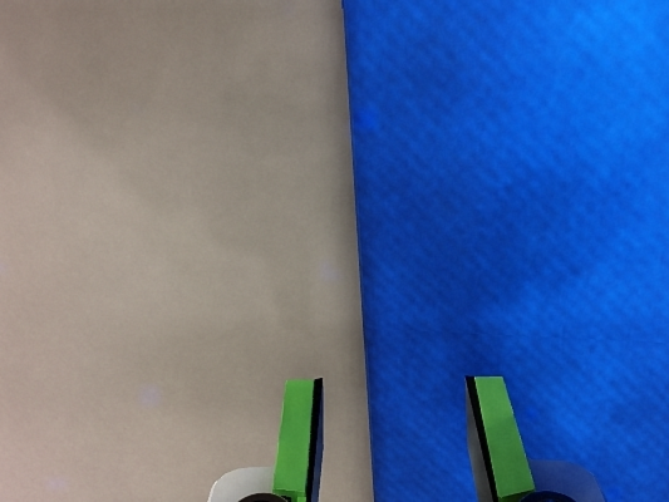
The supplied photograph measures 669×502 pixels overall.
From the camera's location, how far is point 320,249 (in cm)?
17.5

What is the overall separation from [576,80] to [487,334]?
6.3 cm

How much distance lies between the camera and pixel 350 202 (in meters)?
0.17

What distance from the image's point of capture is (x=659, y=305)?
6.18 inches

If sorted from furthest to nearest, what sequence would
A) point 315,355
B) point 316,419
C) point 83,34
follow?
point 315,355
point 83,34
point 316,419

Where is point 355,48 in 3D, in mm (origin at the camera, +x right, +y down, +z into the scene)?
(5, -43, 148)

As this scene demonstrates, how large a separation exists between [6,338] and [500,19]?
0.545 feet

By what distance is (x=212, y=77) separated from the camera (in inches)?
6.41

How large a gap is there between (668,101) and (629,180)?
1.7 centimetres

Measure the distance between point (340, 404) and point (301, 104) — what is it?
83 millimetres

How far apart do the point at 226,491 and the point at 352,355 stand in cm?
6.3

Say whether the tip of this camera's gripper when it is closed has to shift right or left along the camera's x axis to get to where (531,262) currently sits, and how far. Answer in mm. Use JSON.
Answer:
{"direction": "right", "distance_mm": 31}

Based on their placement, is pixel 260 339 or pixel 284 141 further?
pixel 260 339

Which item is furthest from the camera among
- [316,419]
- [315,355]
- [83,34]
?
[315,355]

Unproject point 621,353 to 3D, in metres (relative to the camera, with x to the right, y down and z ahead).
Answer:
(0.067, 0.024, 0.164)

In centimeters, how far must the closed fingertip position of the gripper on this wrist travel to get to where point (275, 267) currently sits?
4.8

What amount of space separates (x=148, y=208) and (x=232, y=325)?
0.127 ft

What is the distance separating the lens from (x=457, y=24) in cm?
14.2

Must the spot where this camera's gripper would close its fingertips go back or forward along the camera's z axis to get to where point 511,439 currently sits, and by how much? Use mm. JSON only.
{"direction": "back", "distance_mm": 28}

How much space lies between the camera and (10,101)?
0.18 meters

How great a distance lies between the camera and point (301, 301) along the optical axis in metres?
0.18

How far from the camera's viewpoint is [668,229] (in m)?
0.15

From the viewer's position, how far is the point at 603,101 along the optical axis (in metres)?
0.14

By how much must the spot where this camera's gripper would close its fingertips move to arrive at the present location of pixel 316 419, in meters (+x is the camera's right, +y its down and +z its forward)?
(-0.018, -0.003, -0.019)

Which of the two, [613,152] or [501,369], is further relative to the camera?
[501,369]

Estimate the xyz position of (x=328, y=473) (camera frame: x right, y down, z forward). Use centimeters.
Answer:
(-0.2, 6.5, 20.4)

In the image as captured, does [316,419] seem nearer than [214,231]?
Yes
